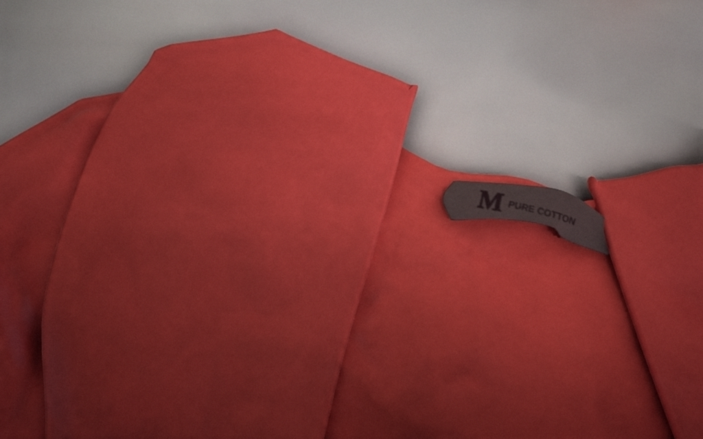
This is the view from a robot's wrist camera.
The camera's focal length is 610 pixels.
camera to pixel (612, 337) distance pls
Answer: roughly 0.205 m
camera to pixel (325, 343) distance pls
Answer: roughly 0.203 m
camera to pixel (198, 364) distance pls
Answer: roughly 0.197 m
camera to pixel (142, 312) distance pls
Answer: roughly 0.201 m
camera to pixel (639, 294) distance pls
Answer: roughly 0.203 m
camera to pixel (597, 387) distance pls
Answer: roughly 0.201 m
